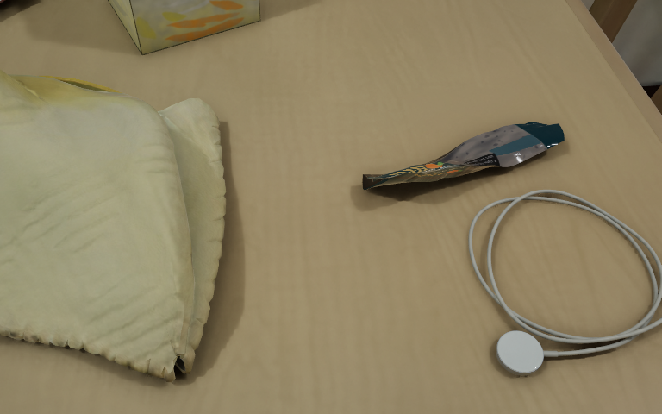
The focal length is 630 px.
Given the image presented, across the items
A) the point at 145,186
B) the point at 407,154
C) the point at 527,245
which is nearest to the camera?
the point at 145,186

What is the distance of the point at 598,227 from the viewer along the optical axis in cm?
44.9

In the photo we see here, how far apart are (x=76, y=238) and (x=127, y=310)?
2.17 inches

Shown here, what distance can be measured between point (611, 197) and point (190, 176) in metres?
0.308

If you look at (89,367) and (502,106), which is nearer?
(89,367)

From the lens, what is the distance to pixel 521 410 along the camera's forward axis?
35.9 centimetres

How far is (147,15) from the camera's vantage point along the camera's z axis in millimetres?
524

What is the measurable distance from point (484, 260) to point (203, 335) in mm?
191

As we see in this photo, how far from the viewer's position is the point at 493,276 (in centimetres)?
41.0

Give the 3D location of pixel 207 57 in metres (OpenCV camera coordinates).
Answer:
(-0.108, -0.131, 0.551)

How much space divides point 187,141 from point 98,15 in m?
0.226

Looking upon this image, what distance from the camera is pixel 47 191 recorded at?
37.9cm

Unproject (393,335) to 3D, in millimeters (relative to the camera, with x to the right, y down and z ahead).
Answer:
(38, 79, 386)

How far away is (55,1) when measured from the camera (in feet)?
1.946

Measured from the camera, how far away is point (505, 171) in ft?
1.575

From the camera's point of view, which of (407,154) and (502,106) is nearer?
(407,154)

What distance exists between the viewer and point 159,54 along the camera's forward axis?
550 millimetres
